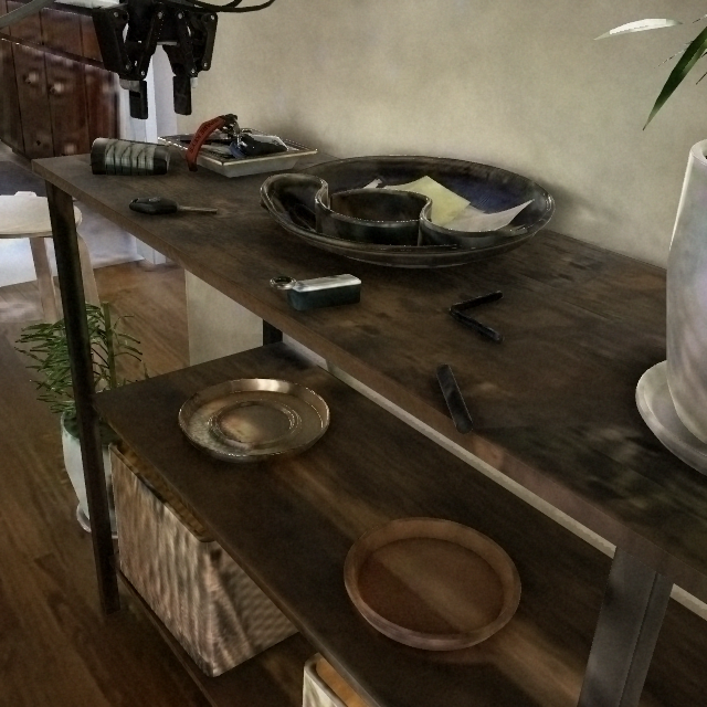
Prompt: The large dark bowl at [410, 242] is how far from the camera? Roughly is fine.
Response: Around 27 in.

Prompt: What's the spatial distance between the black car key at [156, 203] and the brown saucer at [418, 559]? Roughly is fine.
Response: Around 18 in.

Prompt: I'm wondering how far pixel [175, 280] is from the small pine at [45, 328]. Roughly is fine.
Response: Around 53 in.

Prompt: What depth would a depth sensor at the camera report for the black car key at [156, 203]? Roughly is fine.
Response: Around 32 in.

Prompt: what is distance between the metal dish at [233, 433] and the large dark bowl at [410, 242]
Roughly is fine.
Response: Around 19 in.

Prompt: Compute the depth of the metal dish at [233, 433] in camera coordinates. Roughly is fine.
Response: Around 42 in.

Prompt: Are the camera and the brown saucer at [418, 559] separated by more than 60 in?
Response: Nope.

